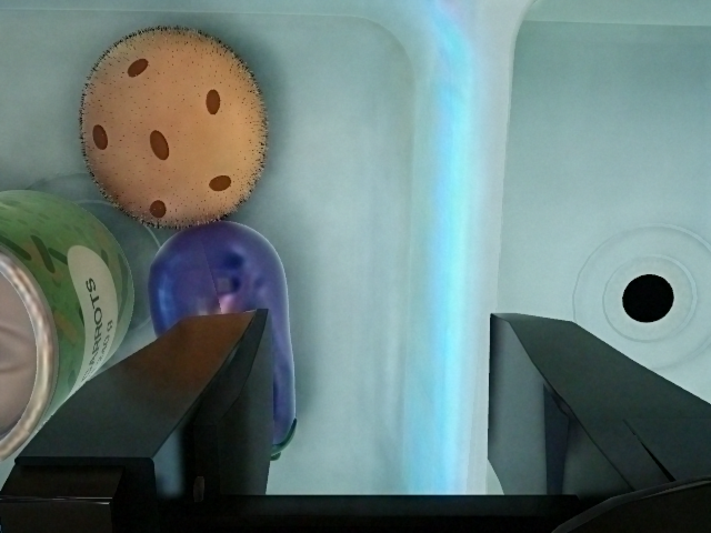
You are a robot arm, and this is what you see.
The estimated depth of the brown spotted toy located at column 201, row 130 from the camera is sixteen centimetres.
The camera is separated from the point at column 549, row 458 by seven centimetres.
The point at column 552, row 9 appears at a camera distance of sixteen centimetres.
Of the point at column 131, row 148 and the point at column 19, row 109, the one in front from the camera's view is the point at column 131, row 148.
